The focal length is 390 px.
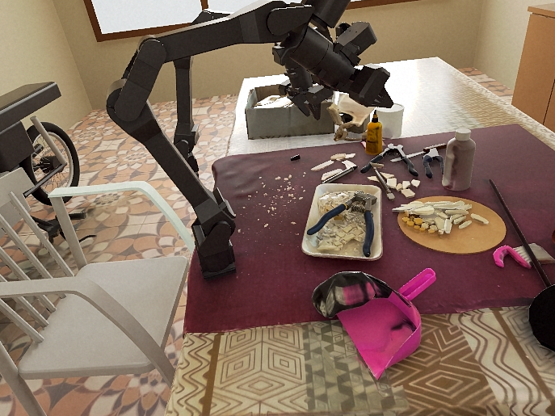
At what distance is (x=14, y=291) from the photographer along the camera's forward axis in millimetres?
887

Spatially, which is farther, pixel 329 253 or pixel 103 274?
pixel 103 274

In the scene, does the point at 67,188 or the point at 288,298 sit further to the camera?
the point at 67,188

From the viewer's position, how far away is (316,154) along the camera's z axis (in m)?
1.193

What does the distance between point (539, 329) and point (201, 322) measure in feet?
1.712

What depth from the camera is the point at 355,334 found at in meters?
0.623

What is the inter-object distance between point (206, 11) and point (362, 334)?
0.781 metres

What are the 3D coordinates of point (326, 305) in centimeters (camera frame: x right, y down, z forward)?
(7.8, 15.5, 62.6)

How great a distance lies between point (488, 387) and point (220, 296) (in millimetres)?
442

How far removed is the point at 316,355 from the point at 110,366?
72.0 cm

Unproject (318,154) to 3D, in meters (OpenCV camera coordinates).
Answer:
(0.125, -0.162, 1.192)

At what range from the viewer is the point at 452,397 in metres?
0.528

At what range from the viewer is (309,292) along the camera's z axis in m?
0.711

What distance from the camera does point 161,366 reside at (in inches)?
40.37

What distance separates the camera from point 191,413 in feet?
1.781

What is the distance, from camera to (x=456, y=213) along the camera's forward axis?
2.746ft

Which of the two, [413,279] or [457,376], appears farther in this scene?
[413,279]
